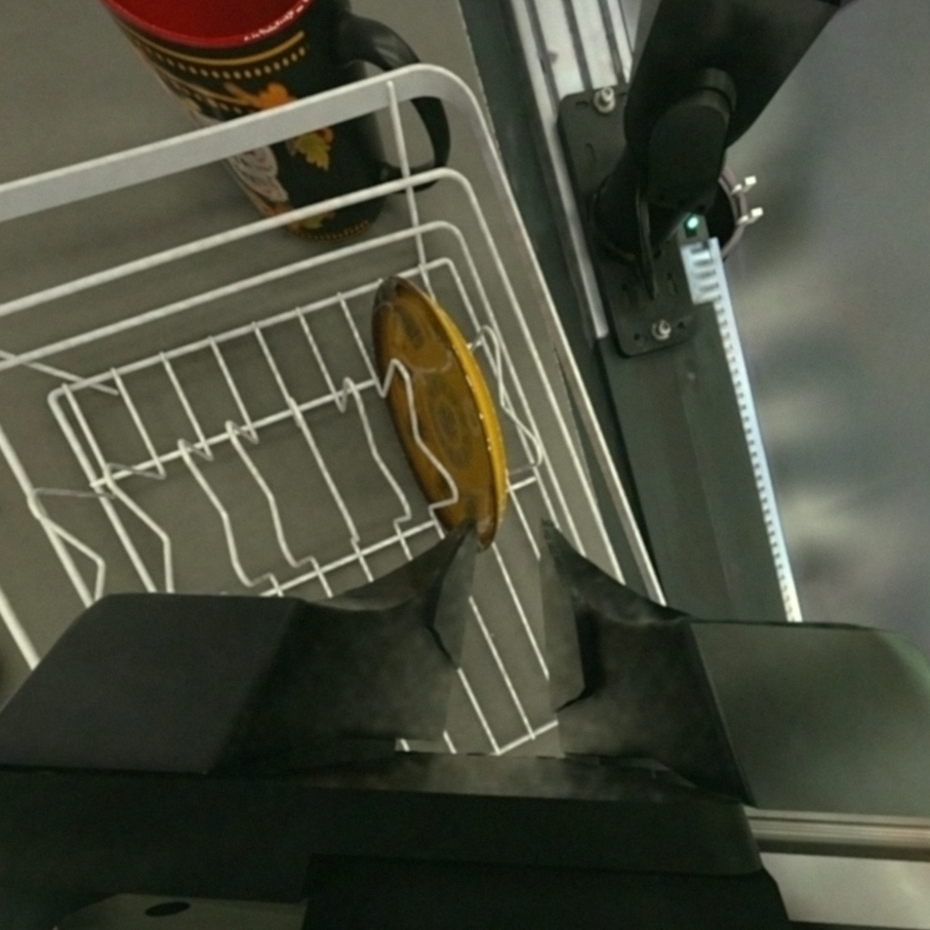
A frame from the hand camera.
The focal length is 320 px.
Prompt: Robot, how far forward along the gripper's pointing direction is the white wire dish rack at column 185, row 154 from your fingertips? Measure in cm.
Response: The gripper's remaining advance to be level with the white wire dish rack is 10.4 cm.

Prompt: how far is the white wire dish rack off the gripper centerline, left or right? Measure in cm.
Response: The arm's lateral step to align the jaws with the white wire dish rack is 13.3 cm left.

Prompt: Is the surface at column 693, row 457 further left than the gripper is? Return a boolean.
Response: false

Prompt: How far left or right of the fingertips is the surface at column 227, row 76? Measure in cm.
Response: The side offset from the fingertips to the surface at column 227, row 76 works out to 12.5 cm left.

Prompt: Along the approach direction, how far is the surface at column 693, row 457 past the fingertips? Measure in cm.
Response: Only counting the approach direction, the surface at column 693, row 457 is forward of the fingertip plane by 12.6 cm.

